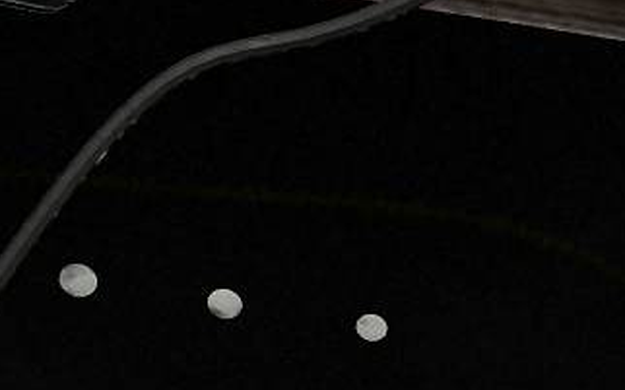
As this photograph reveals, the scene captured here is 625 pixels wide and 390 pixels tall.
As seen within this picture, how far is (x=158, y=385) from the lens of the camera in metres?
0.823

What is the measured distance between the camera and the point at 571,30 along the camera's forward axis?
2.532 ft

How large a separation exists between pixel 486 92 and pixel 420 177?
0.024m

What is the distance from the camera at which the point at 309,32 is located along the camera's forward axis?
715 millimetres

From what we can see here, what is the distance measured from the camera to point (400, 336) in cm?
80.9

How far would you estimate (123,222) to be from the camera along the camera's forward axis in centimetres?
80.5

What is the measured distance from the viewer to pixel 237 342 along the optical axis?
0.815 metres

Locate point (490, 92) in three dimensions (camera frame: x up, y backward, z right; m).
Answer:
(0.020, -0.779, 0.035)

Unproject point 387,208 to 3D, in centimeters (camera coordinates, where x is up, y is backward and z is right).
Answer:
(-0.3, -79.5, 1.5)

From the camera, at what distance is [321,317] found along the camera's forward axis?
31.85 inches

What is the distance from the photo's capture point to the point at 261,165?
794 mm

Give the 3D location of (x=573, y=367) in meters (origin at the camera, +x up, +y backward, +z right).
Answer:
(-0.035, -0.807, 0.053)

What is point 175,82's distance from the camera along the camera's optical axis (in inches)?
28.11
